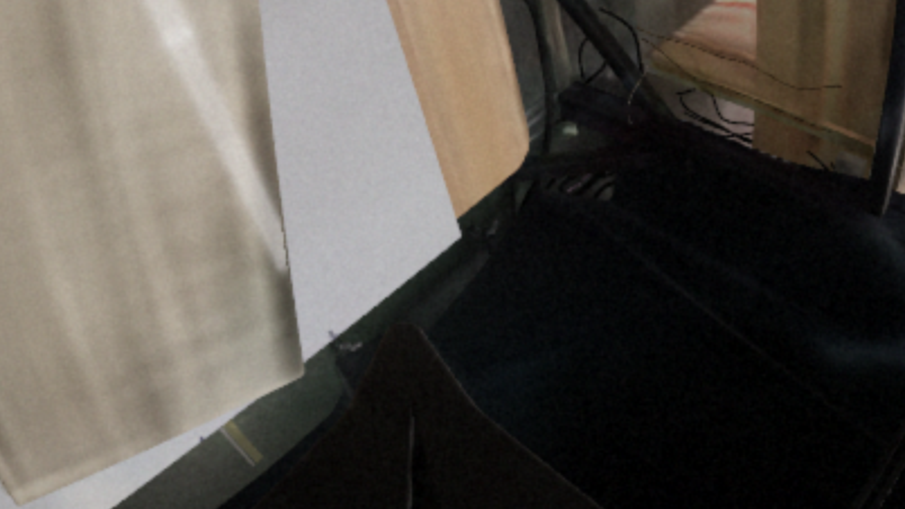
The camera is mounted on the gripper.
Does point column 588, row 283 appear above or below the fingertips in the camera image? above
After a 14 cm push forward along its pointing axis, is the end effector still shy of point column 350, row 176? yes
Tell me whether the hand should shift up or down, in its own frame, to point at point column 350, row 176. down
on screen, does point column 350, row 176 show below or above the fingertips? above
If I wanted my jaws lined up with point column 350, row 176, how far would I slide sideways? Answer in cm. left by 2.1
